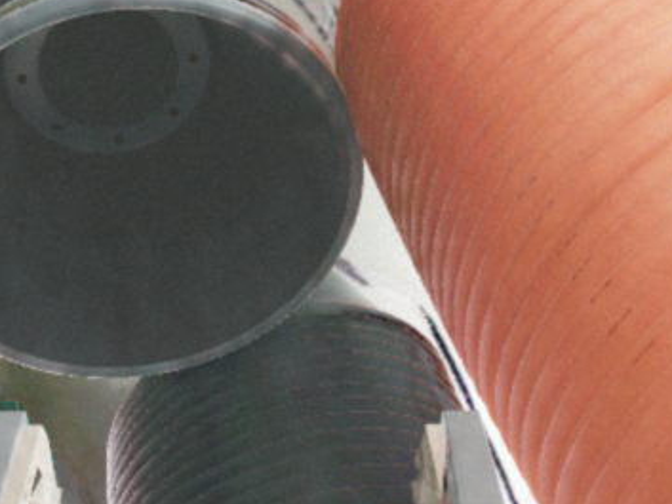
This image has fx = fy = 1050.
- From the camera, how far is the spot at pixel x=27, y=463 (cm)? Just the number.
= 11.0
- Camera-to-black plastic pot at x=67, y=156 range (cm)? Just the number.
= 83.5
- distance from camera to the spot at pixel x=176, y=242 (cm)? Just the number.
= 80.9
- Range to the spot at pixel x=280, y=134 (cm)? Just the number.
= 76.4
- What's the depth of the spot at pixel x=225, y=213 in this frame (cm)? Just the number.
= 80.5
